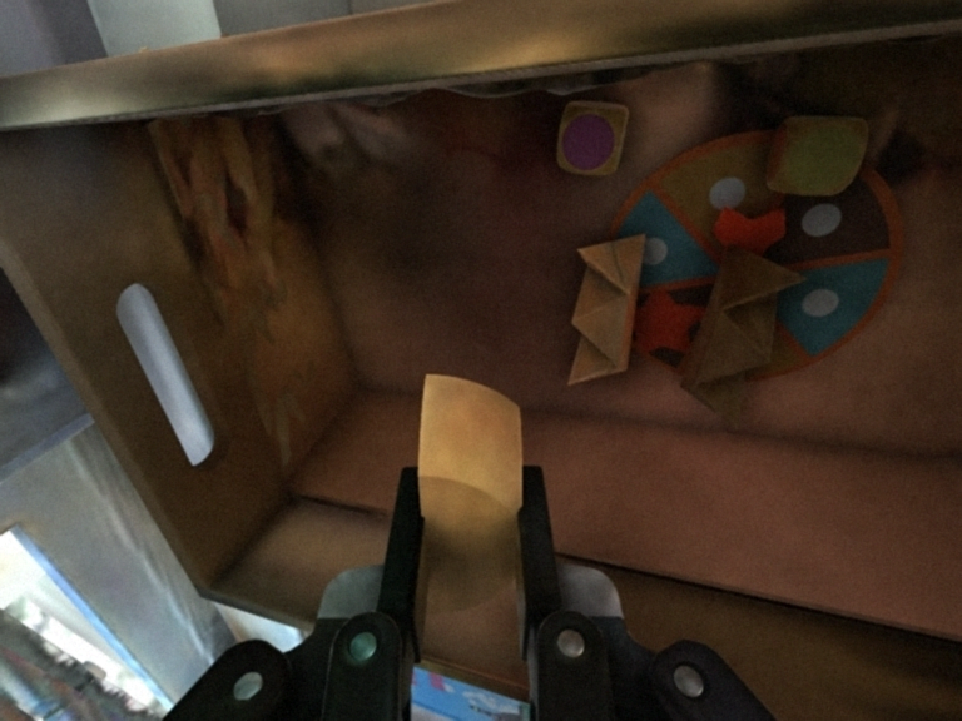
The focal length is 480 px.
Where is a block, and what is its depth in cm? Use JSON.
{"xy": [618, 274], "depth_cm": 17.2}
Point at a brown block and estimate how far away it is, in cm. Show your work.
Pixel: (737, 321)
Edges: (702, 404), (768, 260)
Apparent size = sqrt((768 - 702)^2 + (404 - 260)^2) = 158 px
Real size ≈ 5.7 cm
Depth = focal length * real size / apparent size = 480 * 5.7 / 158 = 17.3 cm
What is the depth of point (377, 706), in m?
0.075
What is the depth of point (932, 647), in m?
0.153
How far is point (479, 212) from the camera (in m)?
0.199
